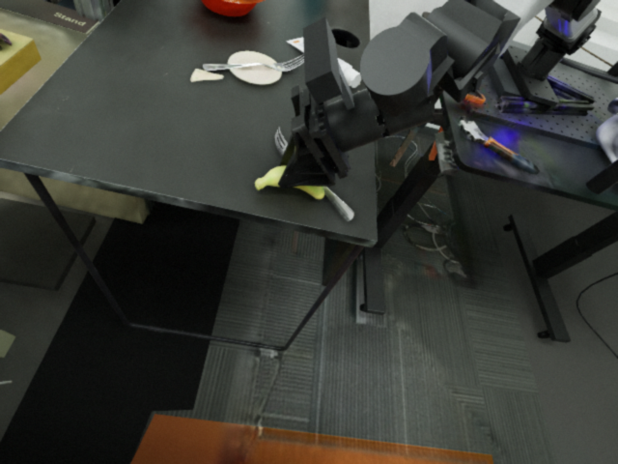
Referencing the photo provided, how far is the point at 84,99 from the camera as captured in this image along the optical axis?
474 mm

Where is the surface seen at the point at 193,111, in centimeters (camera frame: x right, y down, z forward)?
(-17.7, -18.4, 51.4)

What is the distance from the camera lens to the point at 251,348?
3.478 feet

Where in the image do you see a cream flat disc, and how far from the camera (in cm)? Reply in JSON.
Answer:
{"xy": [273, 75], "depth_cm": 60.4}

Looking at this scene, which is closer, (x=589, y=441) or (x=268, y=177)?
(x=268, y=177)

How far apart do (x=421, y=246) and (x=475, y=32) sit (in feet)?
3.988

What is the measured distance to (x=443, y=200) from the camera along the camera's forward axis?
165.1 cm

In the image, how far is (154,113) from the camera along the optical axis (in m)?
0.492

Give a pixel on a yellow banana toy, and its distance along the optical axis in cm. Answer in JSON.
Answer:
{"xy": [266, 180], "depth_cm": 44.8}

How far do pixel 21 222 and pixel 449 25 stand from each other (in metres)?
1.291

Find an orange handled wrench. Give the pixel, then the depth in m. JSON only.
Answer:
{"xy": [515, 159], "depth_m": 0.609}

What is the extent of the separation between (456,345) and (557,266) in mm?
528

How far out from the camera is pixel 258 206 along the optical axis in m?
0.448

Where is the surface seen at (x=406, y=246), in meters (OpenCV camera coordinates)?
(0.415, 0.064, 1.435)

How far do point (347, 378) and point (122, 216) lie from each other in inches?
36.91

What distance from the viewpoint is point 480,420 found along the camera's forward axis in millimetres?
1115

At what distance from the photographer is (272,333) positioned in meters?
1.101

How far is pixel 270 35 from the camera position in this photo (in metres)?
0.685

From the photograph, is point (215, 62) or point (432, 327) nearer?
point (215, 62)

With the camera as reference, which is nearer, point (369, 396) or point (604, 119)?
point (604, 119)
